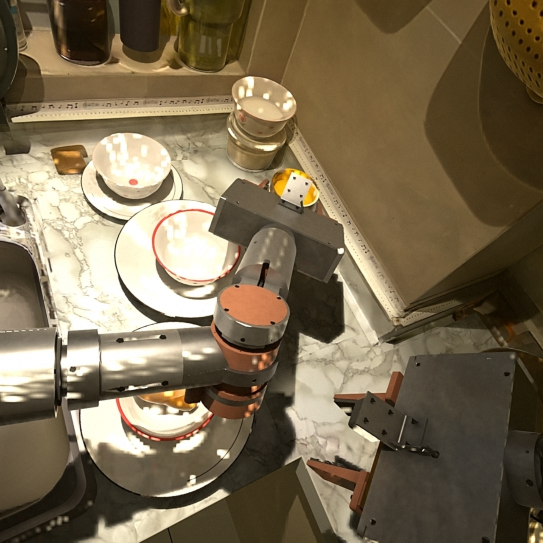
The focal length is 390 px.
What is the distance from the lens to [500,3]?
28.6 centimetres

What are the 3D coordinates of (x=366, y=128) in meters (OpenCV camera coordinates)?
(0.138, -0.208, 0.561)

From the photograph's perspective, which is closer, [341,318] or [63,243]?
[63,243]

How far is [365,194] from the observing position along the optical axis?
596mm

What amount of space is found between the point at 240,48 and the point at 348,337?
1.707 ft

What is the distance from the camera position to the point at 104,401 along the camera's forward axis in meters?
0.441

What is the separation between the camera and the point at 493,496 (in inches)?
8.56

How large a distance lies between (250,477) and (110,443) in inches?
6.57

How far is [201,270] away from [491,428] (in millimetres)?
415

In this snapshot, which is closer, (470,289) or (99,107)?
(99,107)

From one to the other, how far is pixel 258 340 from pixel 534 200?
1.043ft

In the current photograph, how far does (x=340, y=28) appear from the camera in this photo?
1.837 ft

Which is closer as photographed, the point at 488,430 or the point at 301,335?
the point at 488,430

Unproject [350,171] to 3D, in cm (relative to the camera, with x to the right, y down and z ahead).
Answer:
(12.6, -15.9, 61.2)

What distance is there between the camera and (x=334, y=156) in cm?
63.8

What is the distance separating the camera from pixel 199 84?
2.136 ft

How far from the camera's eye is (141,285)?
20.54 inches
